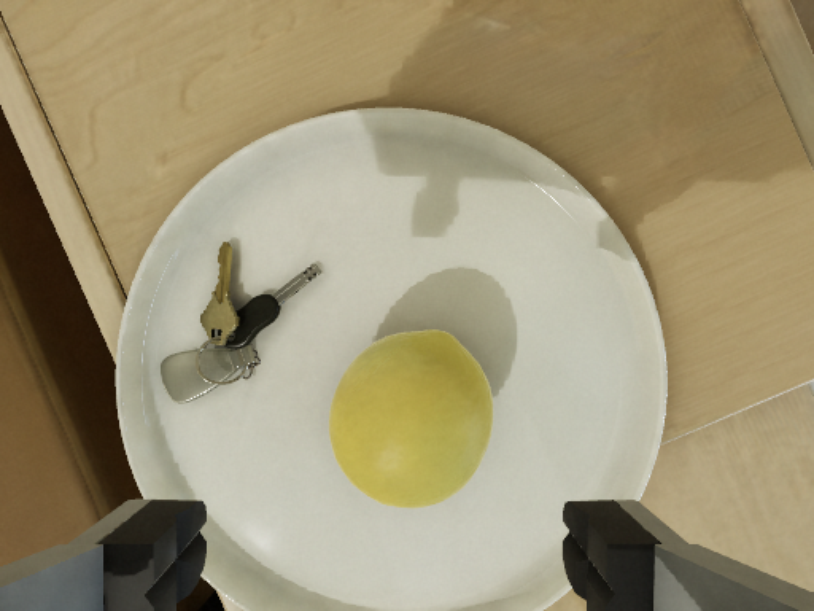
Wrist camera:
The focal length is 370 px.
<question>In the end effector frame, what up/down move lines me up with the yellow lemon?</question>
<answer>Go 1.2 cm up.</answer>
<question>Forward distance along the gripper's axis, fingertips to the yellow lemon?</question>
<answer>About 5.4 cm, forward only.</answer>
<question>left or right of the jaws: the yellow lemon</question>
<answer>Right.</answer>
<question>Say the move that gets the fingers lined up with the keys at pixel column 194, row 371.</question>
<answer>Adjust 10.3 cm left and 1.3 cm up.</answer>
